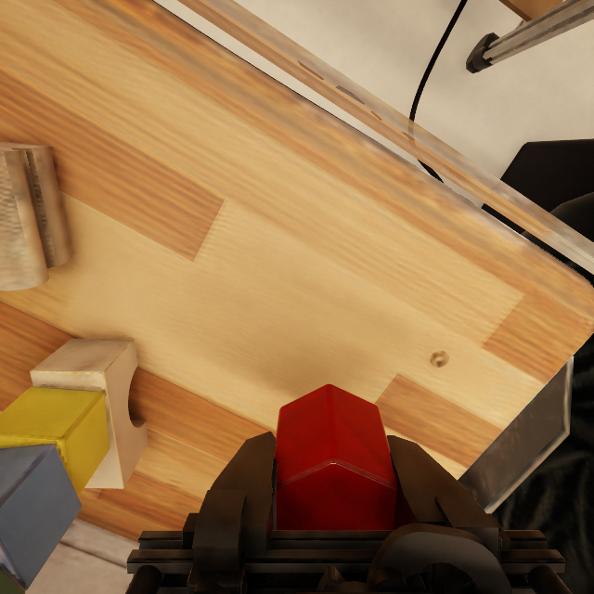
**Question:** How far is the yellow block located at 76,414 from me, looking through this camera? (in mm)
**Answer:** 142 mm from the camera.

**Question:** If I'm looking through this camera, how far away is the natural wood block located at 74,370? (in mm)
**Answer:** 155 mm, roughly.

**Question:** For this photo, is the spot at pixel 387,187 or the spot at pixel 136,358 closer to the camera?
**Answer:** That would be the spot at pixel 387,187.

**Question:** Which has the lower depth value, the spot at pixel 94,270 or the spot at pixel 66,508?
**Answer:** The spot at pixel 66,508 is closer to the camera.

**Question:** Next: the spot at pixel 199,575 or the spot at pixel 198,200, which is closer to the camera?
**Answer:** Looks like the spot at pixel 199,575.

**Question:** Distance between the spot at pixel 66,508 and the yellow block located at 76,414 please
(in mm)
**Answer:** The distance is about 30 mm.

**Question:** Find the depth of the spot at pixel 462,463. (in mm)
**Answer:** Looks like 207 mm.

